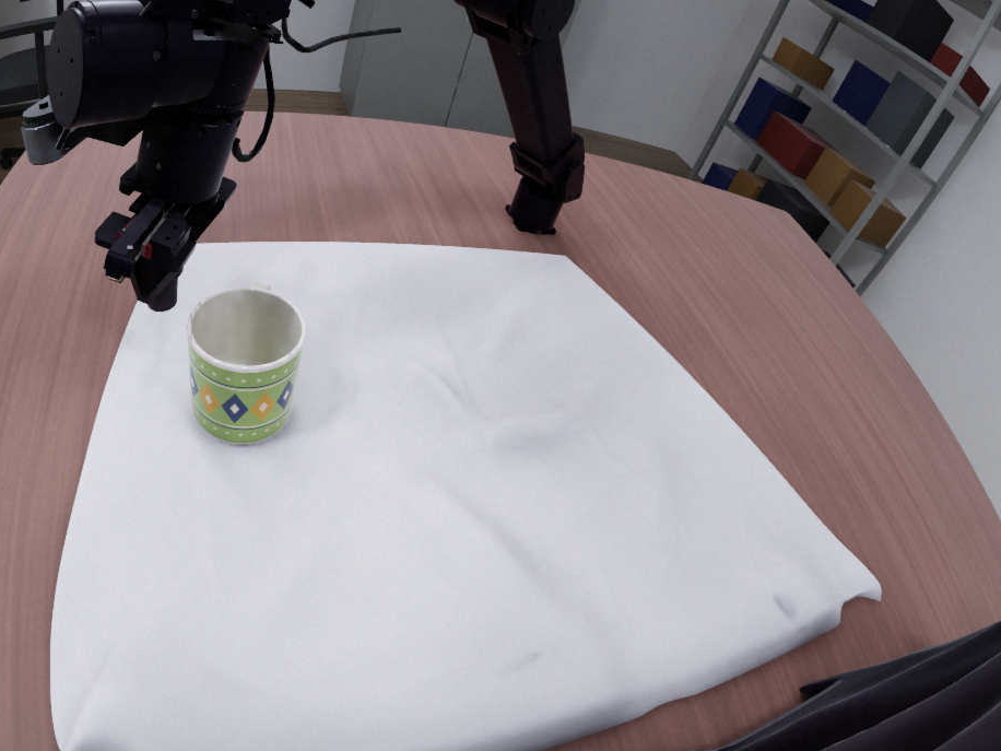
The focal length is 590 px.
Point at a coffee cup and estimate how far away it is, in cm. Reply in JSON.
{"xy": [243, 349], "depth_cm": 43.3}
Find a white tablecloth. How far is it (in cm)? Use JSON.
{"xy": [525, 484], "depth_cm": 45.5}
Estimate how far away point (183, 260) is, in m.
0.316
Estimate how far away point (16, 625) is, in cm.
29.5
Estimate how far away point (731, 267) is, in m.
0.808
